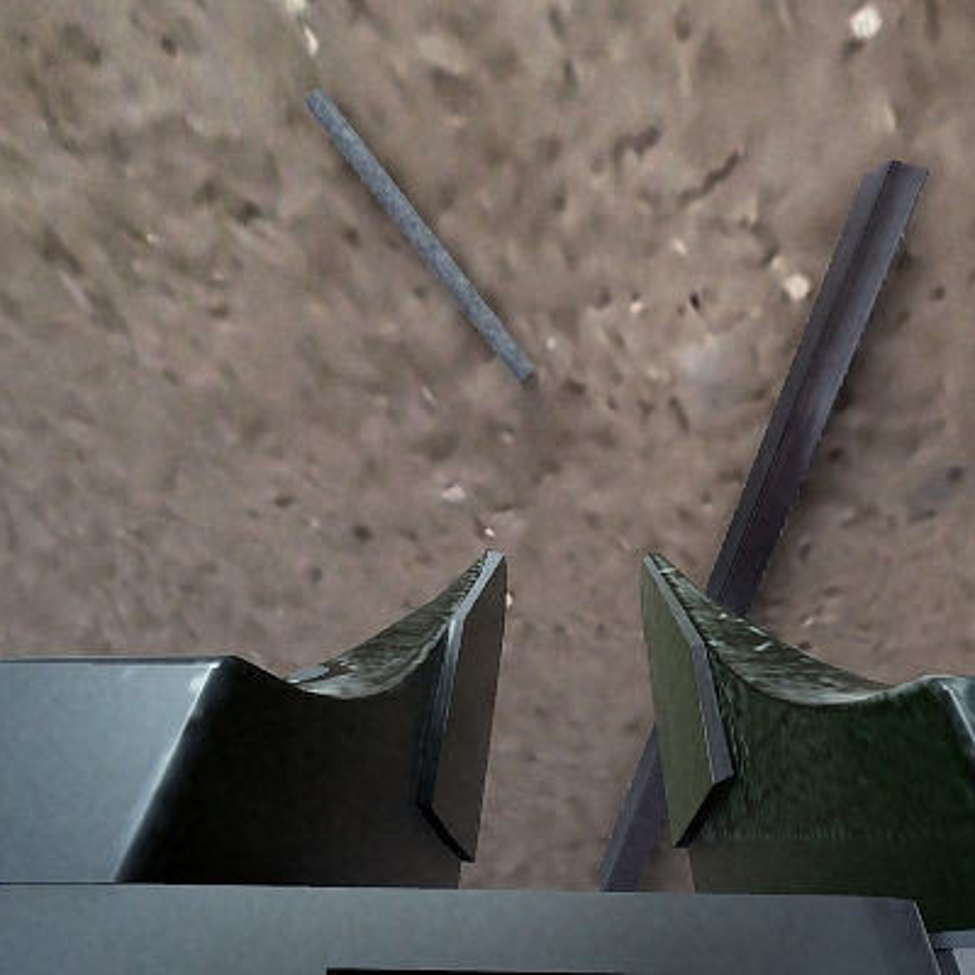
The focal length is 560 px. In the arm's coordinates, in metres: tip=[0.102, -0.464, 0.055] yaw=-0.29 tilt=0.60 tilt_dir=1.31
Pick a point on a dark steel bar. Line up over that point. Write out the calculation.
Dark steel bar: pixel (747, 554)
Where the gripper would land: (574, 444)
Error right in the image: about 0.085 m
Error up in the image: about -0.050 m
Image right, in the arm's axes = (cos(yaw), sin(yaw)) = (cos(-0.29), sin(-0.29)) = (0.958, -0.286)
Image up, in the arm's axes = (-sin(yaw), cos(yaw)) = (0.286, 0.958)
Move = error right * image right + error up * image up = 0.085 * (0.958, -0.286) + (-0.050) * (0.286, 0.958) = (0.067, -0.072) m
New position = tip + move = (0.102, -0.464) + (0.067, -0.072) = (0.169, -0.536) m
Length of the move = sqrt(0.067^2 + (-0.072)^2) = 0.098 m
Lined up before the move (within 0.02 m)? 0.098 >= 0.02, so no
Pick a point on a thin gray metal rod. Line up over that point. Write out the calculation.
Thin gray metal rod: pixel (500, 340)
Where the gripper would land: (574, 444)
Error right in the image: about -0.036 m
Error up in the image: about 0.051 m
Image right, in the arm's axes = (cos(yaw), sin(yaw)) = (cos(-0.29), sin(-0.29)) = (0.958, -0.286)
Image up, in the arm's axes = (-sin(yaw), cos(yaw)) = (0.286, 0.958)
Move = error right * image right + error up * image up = -0.036 * (0.958, -0.286) + 0.051 * (0.286, 0.958) = (-0.020, 0.059) m
New position = tip + move = (0.102, -0.464) + (-0.020, 0.059) = (0.082, -0.405) m
Length of the move = sqrt((-0.020)^2 + 0.059^2) = 0.062 m
Lined up before the move (within 0.02 m)? 0.062 >= 0.02, so no
